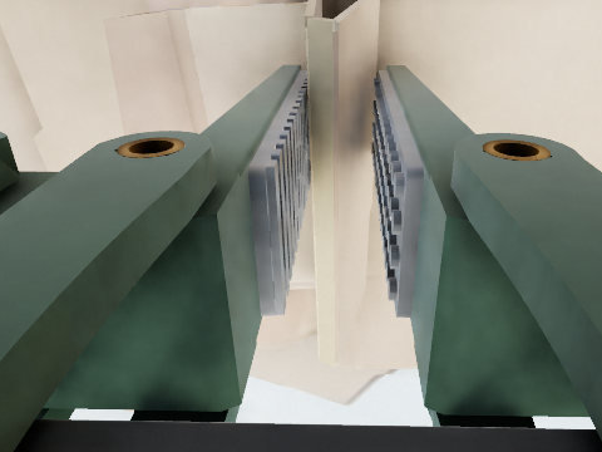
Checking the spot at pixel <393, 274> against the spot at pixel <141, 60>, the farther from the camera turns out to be the spot at pixel <141, 60>.
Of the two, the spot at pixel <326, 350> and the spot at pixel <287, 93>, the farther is the spot at pixel <326, 350>.
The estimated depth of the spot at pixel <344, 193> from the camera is 4.2 in.
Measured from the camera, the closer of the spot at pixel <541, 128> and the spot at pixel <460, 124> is the spot at pixel <460, 124>.
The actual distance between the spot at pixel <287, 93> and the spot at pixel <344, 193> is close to 1.1 in.
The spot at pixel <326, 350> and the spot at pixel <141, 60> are 3.6 in apart.
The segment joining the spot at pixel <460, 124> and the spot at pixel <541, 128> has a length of 3.1 in.
